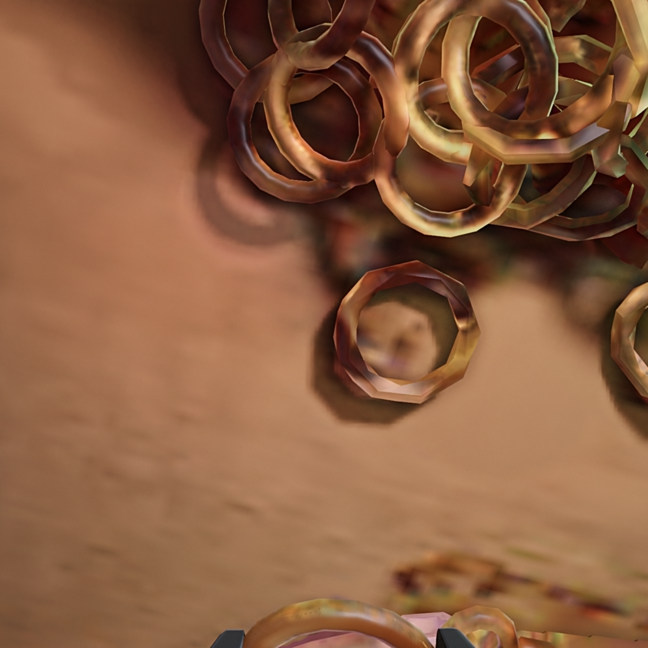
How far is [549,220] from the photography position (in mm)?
130

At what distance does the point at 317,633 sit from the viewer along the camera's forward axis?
0.17m

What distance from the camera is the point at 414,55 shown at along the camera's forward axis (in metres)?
0.10

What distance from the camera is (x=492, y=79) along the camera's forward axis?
0.11m

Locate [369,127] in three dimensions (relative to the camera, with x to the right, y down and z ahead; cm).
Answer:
(0.8, -3.3, 11.8)

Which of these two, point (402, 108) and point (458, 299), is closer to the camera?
point (402, 108)

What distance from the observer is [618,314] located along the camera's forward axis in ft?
0.45

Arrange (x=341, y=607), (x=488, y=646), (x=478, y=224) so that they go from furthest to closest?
(x=488, y=646), (x=478, y=224), (x=341, y=607)

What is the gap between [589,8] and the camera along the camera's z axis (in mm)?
113

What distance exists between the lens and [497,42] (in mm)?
117

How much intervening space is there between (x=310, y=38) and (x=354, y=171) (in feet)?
0.07

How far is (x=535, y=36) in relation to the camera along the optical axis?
100 millimetres

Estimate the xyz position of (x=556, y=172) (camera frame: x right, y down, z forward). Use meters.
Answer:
(0.042, -0.028, 0.127)

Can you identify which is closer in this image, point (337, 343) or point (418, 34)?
point (418, 34)

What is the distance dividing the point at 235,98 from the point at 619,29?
59 mm

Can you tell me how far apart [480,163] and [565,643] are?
119 millimetres
